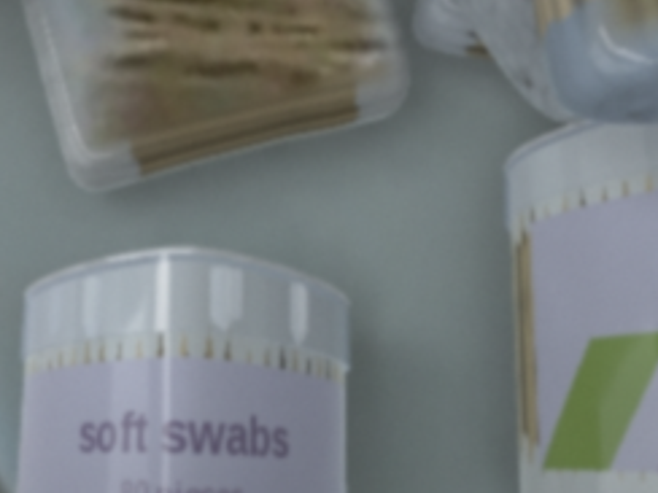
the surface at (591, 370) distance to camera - 14.2 centimetres
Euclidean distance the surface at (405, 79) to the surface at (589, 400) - 7.3 centimetres
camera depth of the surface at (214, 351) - 11.0 centimetres
